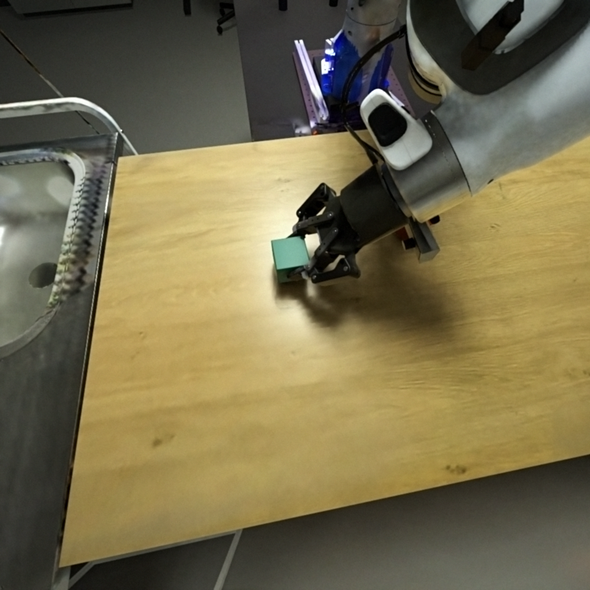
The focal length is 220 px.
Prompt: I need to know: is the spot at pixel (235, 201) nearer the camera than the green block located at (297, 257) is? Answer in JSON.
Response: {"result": false}

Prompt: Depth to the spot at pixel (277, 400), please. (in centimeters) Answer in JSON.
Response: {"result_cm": 31.1}

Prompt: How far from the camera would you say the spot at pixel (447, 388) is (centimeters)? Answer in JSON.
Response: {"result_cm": 31.7}

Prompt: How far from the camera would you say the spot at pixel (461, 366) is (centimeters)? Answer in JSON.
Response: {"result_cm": 32.7}

